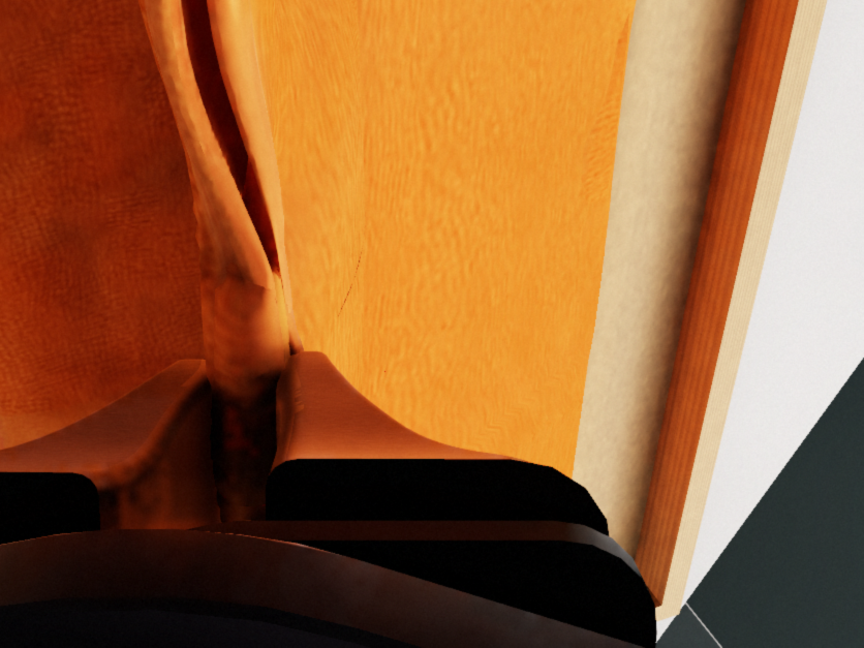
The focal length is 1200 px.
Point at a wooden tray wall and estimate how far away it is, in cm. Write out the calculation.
Position in the image: (679, 499)
Edge pixels: (688, 290), (753, 305)
Apparent size = sqrt((753 - 688)^2 + (305 - 290)^2) = 67 px
Physical size: about 1.9 cm
Distance from the camera = focal length * physical size / apparent size = 1200 * 1.9 / 67 = 34.0 cm
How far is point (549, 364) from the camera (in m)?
0.297
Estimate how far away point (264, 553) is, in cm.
6.1
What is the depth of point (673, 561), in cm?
37.5
